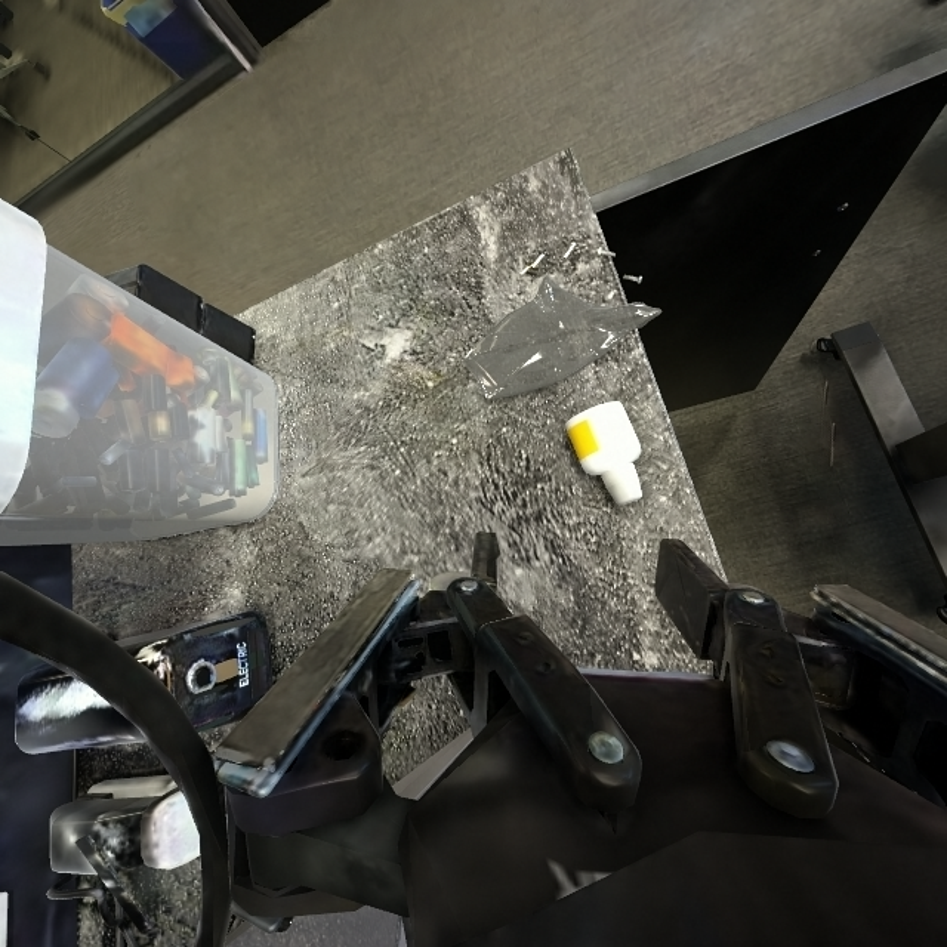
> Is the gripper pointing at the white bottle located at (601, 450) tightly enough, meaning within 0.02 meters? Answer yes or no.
no
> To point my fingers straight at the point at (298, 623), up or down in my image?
That's a move down.
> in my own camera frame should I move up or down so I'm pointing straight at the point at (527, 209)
Up, as the camera sees it.
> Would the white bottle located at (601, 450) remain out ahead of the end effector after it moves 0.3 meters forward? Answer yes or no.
no
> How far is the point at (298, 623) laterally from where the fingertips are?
For the point at (298, 623): 0.20 meters left.
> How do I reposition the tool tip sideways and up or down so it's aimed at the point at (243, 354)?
The move is 0.28 meters left and 0.06 meters up.
